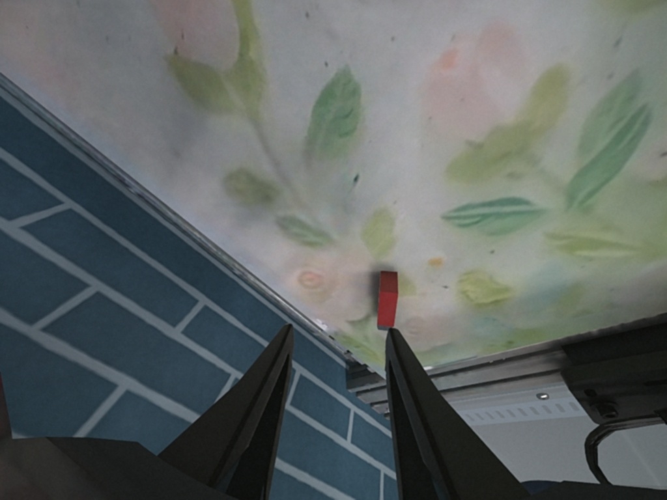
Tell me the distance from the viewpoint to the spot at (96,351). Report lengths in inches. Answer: around 6.0 in
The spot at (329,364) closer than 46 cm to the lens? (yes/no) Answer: yes
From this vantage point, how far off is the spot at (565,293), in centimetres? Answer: around 14.7 cm
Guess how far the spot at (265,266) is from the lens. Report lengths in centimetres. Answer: around 18.9 cm
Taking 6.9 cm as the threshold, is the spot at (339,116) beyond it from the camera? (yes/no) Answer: yes
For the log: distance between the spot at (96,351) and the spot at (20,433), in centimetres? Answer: around 4.3 cm
